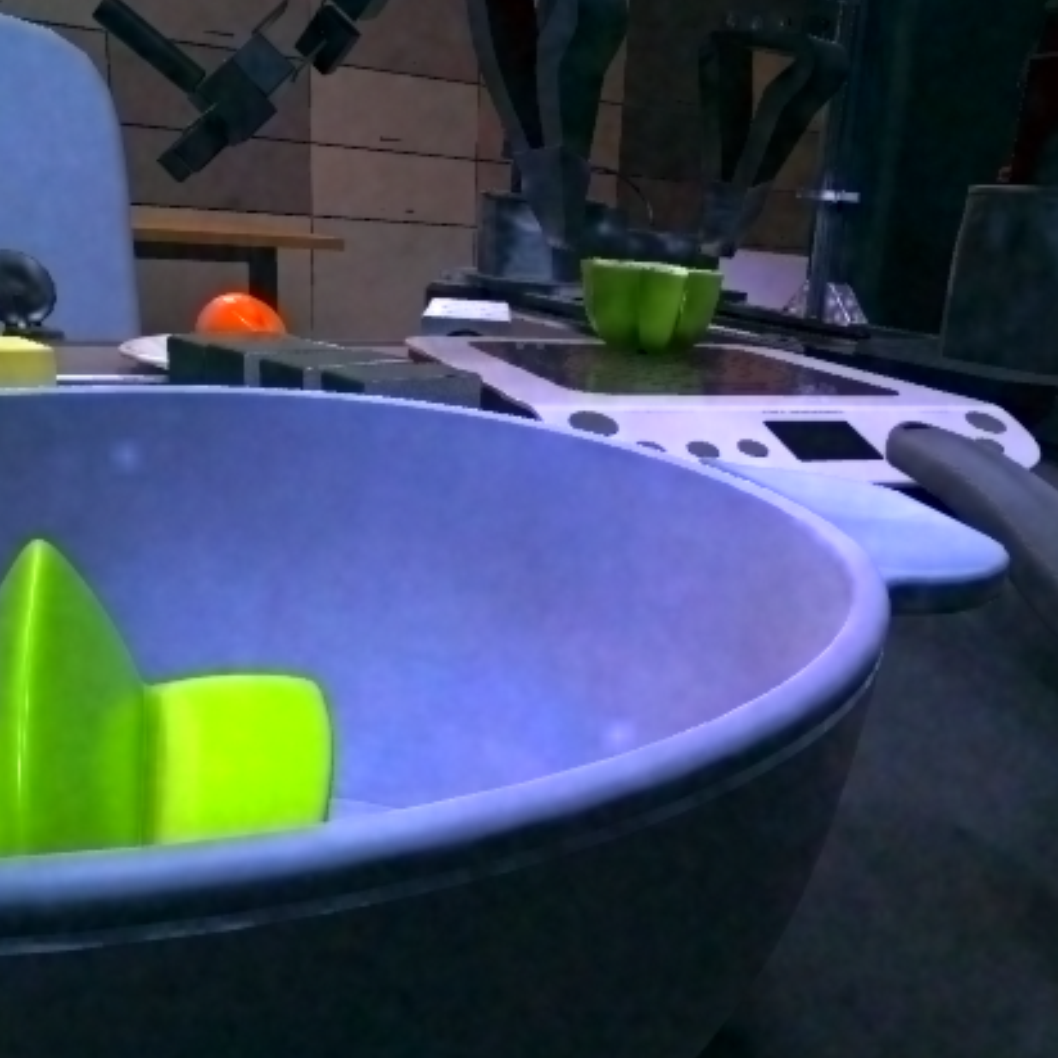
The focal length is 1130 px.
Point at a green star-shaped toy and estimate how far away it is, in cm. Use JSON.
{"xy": [630, 322], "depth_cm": 38.6}
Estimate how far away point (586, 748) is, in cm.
14.1
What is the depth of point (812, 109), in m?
0.40
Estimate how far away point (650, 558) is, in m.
0.14
